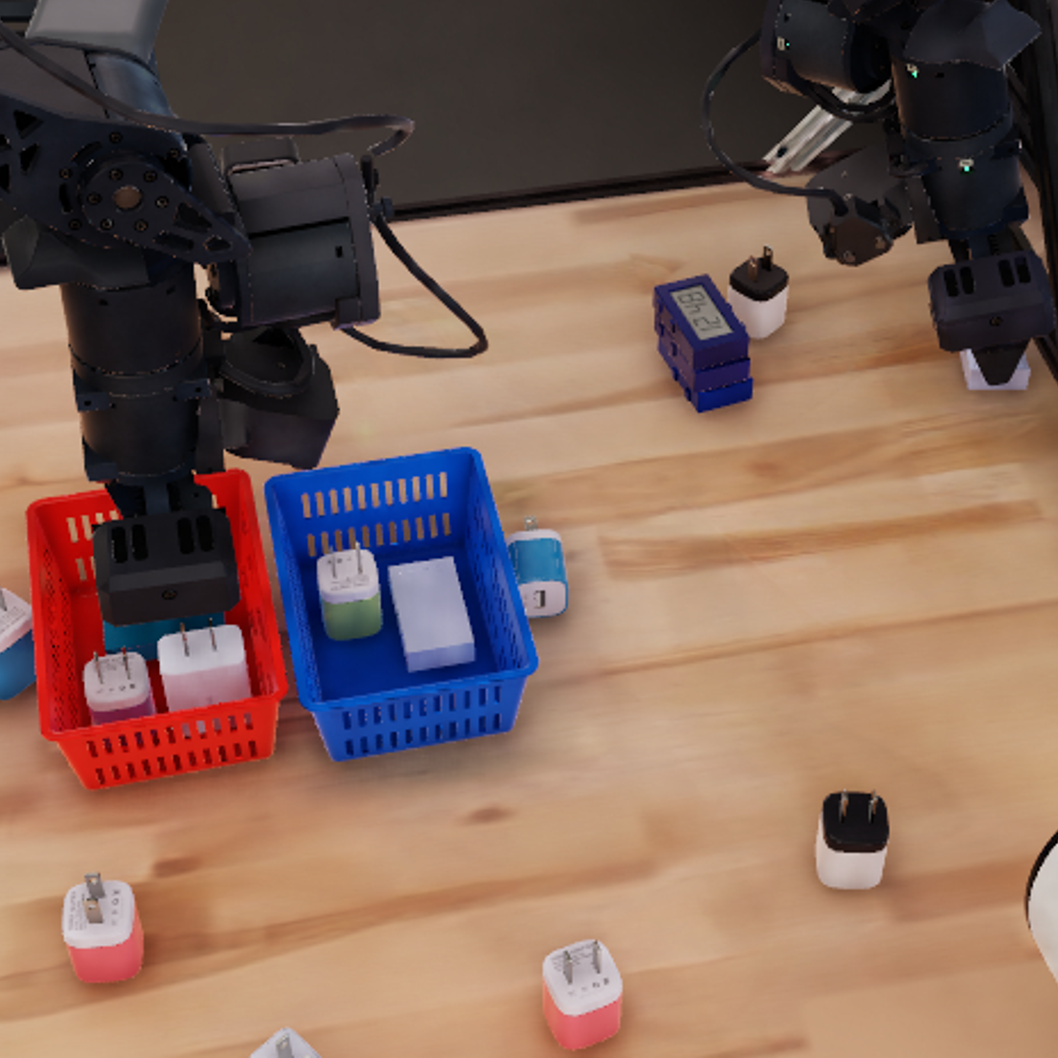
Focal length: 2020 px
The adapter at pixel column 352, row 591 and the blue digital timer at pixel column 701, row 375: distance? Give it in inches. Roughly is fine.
10 in
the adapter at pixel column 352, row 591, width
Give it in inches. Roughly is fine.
1 in
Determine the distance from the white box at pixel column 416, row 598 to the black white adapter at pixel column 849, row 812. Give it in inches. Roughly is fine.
10 in
